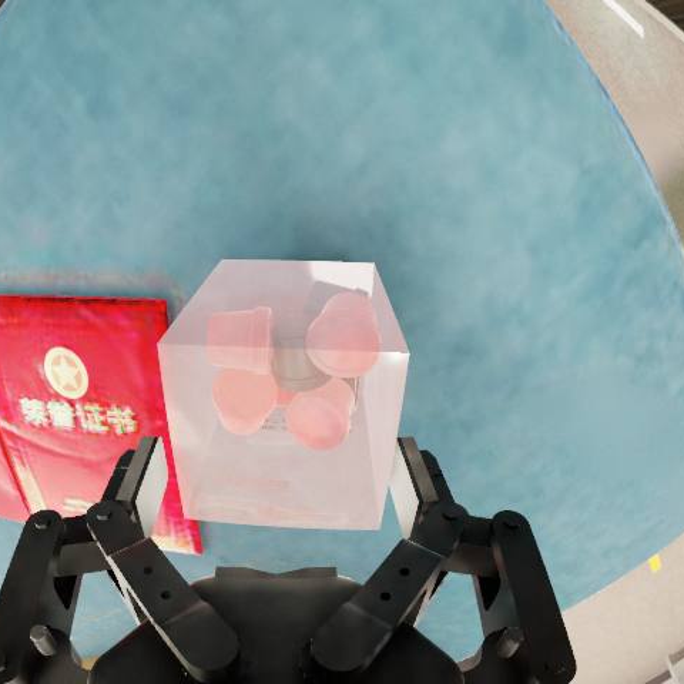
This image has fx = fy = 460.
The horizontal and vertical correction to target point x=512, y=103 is 121 mm to the right and 140 mm up.
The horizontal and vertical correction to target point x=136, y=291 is 83 mm to the left and 28 mm up.
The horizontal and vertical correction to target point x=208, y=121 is 36 mm to the left and 122 mm up.
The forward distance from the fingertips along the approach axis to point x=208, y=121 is 102 mm.
